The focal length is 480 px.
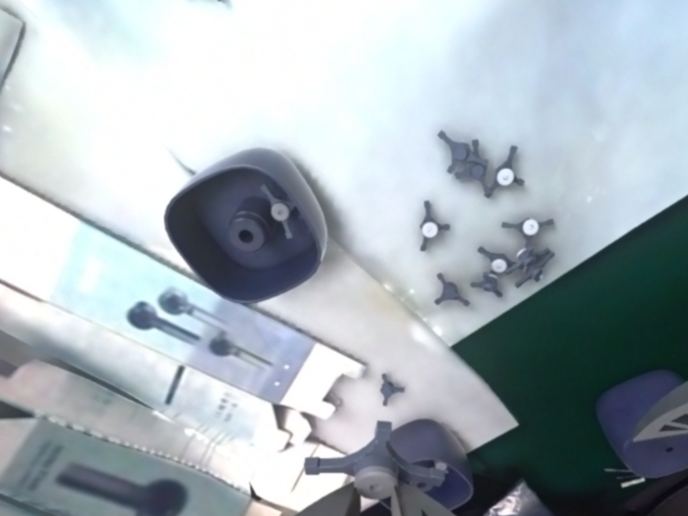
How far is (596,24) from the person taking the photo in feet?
0.94

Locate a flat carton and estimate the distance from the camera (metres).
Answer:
[173,322], 0.382 metres

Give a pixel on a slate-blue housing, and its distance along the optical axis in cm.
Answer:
(232, 253), 36.0 cm

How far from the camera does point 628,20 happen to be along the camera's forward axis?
0.28 metres

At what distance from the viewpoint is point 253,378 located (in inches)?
15.72

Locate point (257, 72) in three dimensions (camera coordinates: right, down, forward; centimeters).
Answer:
(-4.9, -10.9, 31.9)

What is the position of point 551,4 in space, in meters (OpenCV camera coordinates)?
(0.122, -0.143, 0.286)

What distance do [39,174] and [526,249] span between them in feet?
1.13

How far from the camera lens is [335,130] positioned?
330 mm

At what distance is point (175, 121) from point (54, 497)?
0.31 m

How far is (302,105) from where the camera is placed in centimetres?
32.5

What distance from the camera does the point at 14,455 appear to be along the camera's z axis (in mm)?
385

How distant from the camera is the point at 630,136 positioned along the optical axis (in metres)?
0.31

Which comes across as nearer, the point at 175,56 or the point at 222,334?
the point at 175,56

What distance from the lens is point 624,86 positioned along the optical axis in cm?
30.0

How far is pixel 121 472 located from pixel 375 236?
293 mm

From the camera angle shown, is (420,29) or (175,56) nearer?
(420,29)

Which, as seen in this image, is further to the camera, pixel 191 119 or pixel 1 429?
pixel 1 429

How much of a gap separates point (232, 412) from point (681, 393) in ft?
1.15
